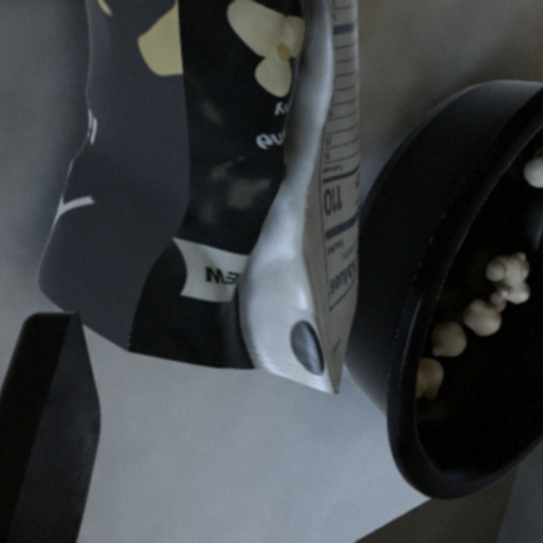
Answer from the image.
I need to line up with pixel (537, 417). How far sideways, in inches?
2.8 right
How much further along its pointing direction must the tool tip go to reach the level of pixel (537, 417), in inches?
8.9
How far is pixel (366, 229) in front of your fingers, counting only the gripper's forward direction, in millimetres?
204
